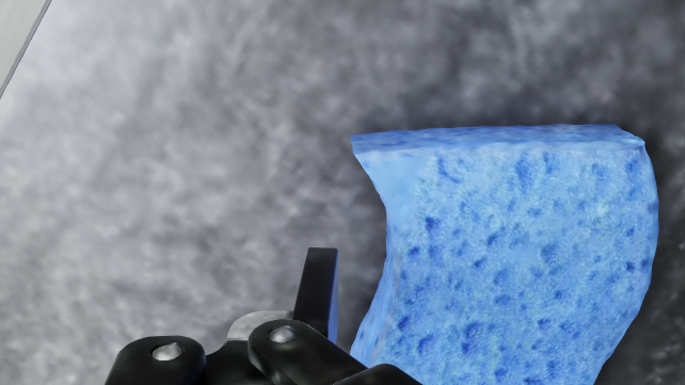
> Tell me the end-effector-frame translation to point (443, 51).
For the jaws to reach point (443, 51), they need to travel 1.8 centimetres left, 5.0 centimetres up and 2.4 centimetres forward.
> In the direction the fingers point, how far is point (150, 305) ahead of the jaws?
Looking down the gripper's axis, the fingertips are behind point (150, 305) by 2.4 centimetres.
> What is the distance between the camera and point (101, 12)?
The range from the camera to point (101, 12) is 17.1 centimetres.
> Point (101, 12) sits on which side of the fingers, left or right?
To reach point (101, 12), the hand has to go left.
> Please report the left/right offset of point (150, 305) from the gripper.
Centering the tool tip on point (150, 305) calls for a sideways translation of 10.4 centimetres left.
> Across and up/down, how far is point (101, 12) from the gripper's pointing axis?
To center point (101, 12) on the tool axis, the gripper moves 10.4 centimetres left and 6.0 centimetres up.
